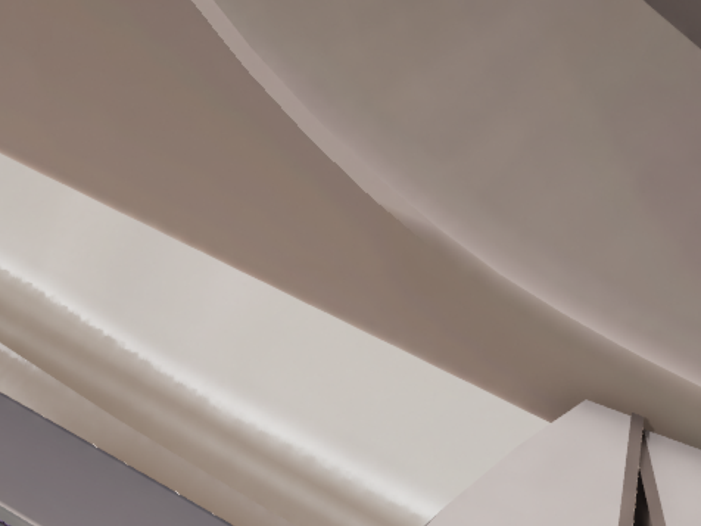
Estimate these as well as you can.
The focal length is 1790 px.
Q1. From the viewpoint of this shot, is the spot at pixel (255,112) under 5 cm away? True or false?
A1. false

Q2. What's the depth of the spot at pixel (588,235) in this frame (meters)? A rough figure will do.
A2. 0.09 m

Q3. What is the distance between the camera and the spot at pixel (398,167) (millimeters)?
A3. 93 mm

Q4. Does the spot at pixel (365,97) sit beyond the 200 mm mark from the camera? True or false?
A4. false

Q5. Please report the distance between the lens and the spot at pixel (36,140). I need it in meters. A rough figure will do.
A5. 0.11 m

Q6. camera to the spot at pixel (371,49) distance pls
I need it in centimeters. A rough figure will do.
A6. 9 cm

